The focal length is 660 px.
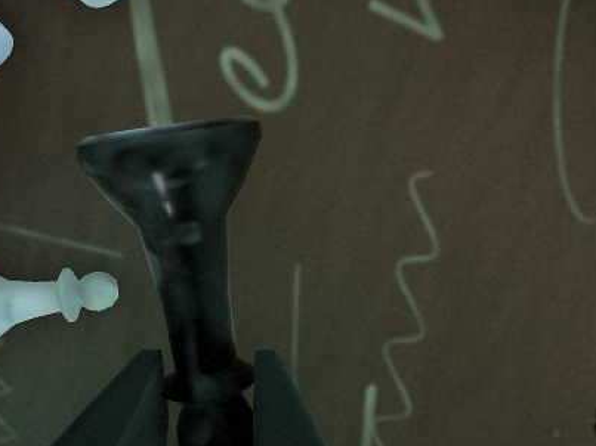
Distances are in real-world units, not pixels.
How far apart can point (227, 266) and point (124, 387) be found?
2.2cm

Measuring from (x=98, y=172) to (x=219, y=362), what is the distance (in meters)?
0.031

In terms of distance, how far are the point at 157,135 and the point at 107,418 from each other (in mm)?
33

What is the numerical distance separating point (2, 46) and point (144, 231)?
0.270 feet

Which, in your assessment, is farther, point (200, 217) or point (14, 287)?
point (14, 287)

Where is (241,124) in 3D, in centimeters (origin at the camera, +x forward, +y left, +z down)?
(8.2, 0.7, -1.2)

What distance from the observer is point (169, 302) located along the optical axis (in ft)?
0.291

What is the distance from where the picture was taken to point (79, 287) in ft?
0.483

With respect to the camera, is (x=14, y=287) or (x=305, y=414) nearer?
(x=305, y=414)

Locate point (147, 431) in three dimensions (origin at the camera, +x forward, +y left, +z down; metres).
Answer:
(0.080, 0.019, 0.026)

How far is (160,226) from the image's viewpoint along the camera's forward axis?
8.5 centimetres

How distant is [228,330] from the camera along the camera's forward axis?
0.091 metres

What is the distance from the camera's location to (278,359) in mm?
88

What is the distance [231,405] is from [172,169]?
0.035 meters

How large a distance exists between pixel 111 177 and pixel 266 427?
0.116 feet

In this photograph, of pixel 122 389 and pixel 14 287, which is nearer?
pixel 122 389

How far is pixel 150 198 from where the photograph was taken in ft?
0.266

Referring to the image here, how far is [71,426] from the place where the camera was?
69 millimetres

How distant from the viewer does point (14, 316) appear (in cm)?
14.5

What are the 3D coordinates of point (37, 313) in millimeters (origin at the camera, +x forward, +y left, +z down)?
(147, 60, 21)

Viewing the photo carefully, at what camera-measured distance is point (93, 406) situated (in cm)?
7.3
